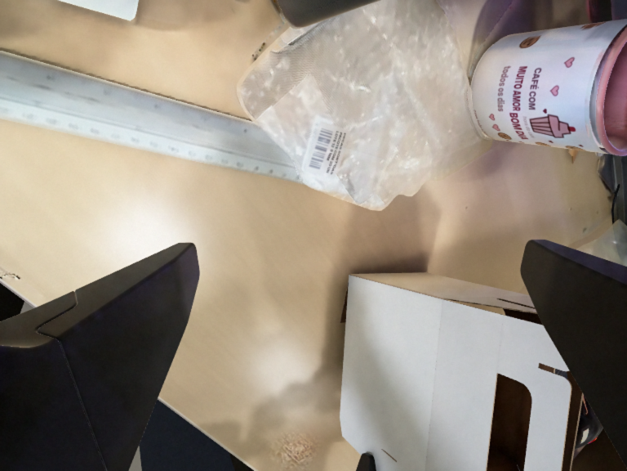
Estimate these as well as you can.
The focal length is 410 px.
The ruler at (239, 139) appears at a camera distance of 0.258m.
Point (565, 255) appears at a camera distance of 0.093m.
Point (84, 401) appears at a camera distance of 0.066m.
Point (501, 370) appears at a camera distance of 0.204m.
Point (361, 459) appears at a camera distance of 0.293m.
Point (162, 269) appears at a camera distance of 0.089m.
